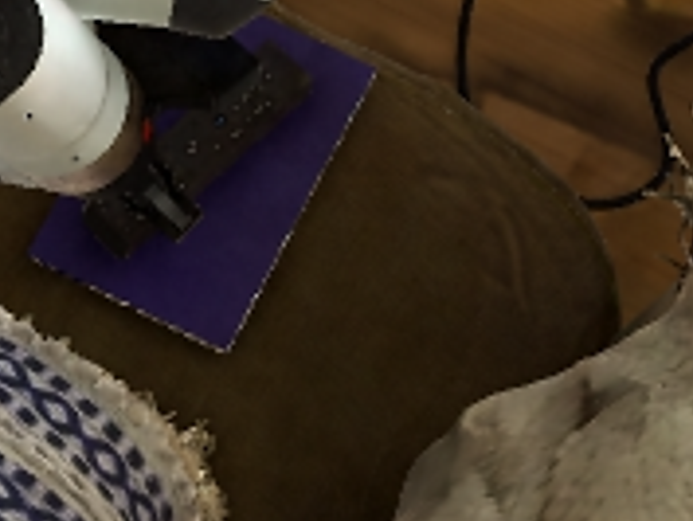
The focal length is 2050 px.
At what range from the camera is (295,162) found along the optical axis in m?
1.417

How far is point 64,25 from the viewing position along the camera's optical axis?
106.7 centimetres

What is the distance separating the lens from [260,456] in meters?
1.387

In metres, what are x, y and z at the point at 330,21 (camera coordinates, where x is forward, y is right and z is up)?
(2.019, -0.016, 0.233)

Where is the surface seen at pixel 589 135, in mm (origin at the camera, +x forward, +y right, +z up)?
(2002, 231, 120)

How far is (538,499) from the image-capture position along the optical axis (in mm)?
1198

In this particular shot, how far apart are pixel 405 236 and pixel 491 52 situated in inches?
25.02

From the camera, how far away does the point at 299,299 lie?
1.405 metres

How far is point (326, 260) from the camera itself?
1.412m

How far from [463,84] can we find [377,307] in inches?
24.55

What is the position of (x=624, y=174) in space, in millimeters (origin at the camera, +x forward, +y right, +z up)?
(1991, 263, 82)

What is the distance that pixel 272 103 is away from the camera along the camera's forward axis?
4.584 ft

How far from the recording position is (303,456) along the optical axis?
1.390 m

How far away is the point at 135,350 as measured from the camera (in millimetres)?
1393

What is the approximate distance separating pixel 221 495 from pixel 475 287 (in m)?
0.227
